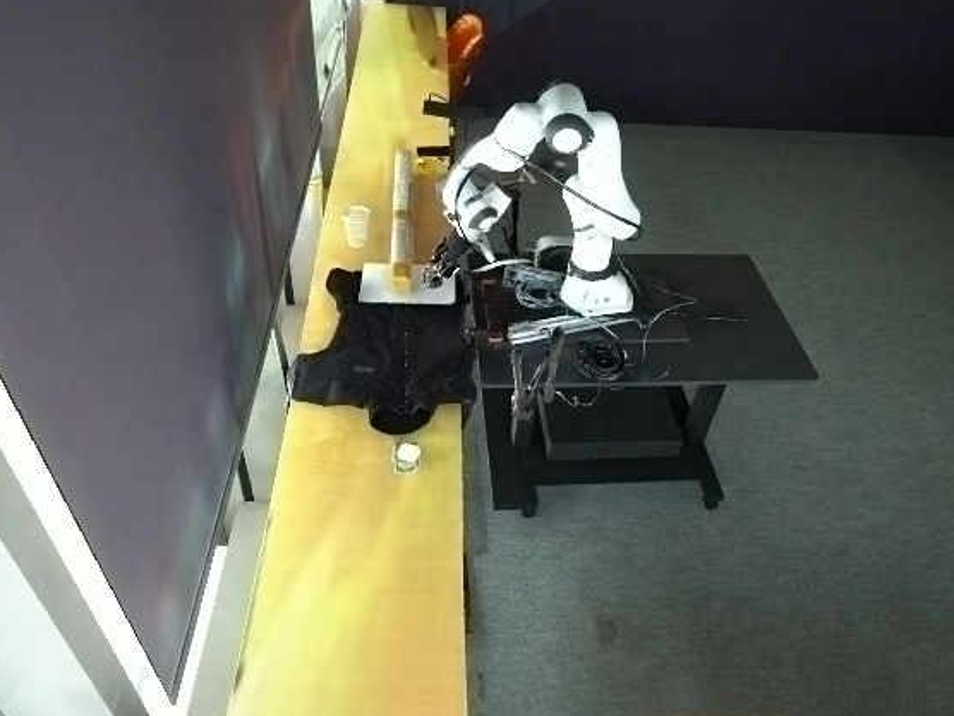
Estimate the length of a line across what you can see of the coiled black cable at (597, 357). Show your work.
Real size ≈ 14.8 cm
Edge pixels: (581, 348), (627, 373)
Apparent size = √((627 - 581)² + (373 - 348)²) = 52 px
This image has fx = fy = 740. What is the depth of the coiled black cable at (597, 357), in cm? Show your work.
Distance = focal length · real size / apparent size = 740 · 14.8 / 52 = 210.6 cm
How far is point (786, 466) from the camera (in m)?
2.827
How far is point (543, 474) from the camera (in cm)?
258.0
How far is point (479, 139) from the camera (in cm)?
193.2
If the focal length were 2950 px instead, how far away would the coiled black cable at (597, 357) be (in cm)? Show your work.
Distance = focal length · real size / apparent size = 2950 · 14.8 / 52 = 839.6 cm
